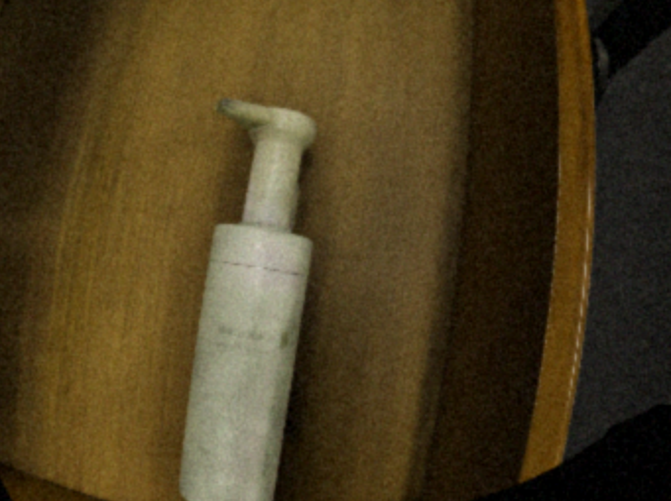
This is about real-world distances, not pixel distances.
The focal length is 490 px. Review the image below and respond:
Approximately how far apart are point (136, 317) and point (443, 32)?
0.23 m

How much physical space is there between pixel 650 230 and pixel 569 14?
31.84 inches

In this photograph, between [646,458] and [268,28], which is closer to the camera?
[646,458]

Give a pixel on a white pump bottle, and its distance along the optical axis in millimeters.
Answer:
(241,317), 194 millimeters

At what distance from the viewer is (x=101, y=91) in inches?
9.89

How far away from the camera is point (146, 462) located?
232mm

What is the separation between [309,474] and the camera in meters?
0.23

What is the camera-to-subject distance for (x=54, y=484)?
22.9 cm

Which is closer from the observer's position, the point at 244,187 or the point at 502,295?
the point at 502,295

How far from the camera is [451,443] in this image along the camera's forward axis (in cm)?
19.5

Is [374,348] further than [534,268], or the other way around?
[374,348]

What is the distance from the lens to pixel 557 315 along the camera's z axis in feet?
0.40

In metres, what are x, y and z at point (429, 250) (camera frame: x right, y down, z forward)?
(0.047, 0.000, 0.241)

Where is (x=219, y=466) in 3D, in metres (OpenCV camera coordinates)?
(-0.048, 0.091, 0.188)

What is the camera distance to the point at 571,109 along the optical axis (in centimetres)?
12.8

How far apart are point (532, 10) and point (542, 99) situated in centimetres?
3.9

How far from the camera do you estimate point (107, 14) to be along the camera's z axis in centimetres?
25.6
